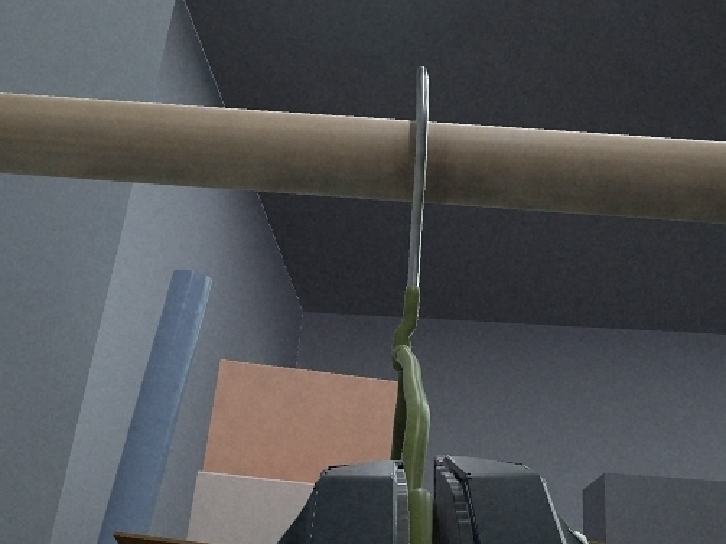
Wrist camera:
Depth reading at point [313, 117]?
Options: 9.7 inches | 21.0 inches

9.7 inches

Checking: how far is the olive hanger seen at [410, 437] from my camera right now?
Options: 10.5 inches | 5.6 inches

5.6 inches

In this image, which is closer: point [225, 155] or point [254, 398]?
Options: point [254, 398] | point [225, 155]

point [225, 155]

